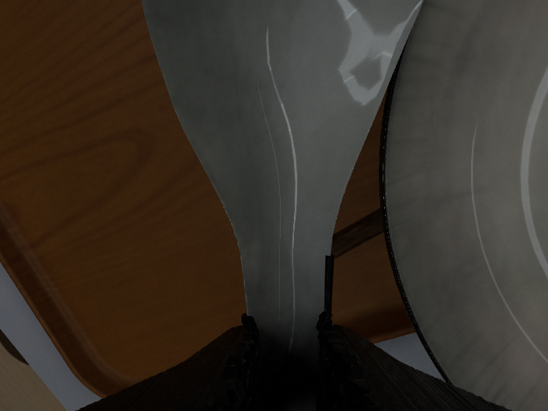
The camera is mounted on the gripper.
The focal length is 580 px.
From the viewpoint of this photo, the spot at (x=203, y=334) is 292 mm away.
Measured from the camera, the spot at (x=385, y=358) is 74 mm away.
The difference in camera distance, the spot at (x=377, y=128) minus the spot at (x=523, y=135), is 95 mm.
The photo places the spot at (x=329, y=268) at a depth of 95 mm.
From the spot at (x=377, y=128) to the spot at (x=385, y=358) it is 160 mm.
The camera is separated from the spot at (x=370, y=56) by 90 mm.
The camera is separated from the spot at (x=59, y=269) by 310 mm.
